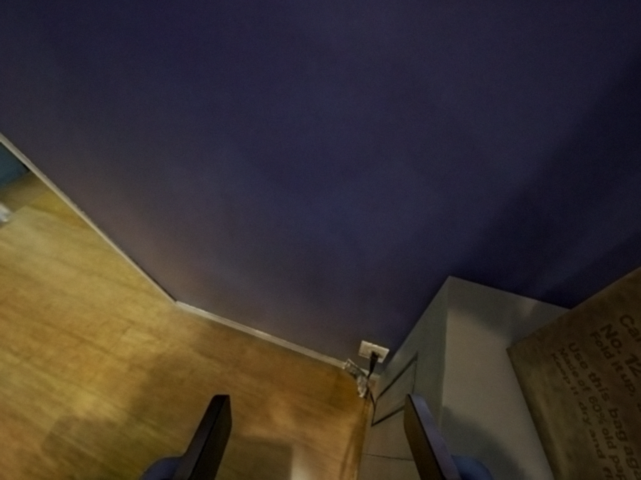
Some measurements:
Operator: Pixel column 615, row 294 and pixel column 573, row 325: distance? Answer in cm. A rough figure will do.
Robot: 5 centimetres
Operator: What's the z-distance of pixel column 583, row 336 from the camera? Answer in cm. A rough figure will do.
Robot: 22 centimetres
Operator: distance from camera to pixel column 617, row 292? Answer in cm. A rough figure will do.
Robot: 19 centimetres
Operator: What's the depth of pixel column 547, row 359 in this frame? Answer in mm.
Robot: 256 millimetres
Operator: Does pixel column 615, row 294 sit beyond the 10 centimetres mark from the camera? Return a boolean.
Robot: true
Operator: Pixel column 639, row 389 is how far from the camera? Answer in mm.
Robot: 181 millimetres
